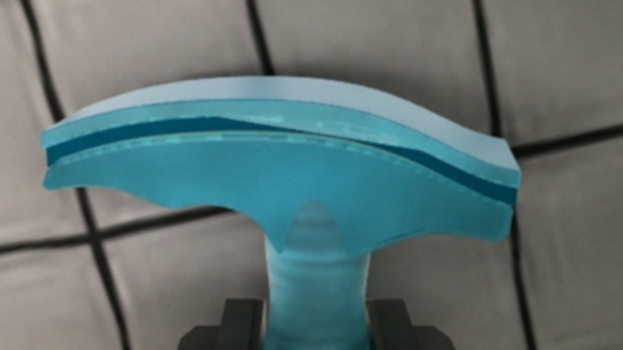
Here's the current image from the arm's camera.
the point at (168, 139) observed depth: 131 millimeters
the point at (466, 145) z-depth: 133 millimeters
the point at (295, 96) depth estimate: 130 millimeters
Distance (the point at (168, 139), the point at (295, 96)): 19 millimeters
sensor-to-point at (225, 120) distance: 131 millimeters
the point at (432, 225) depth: 133 millimeters
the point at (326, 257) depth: 135 millimeters
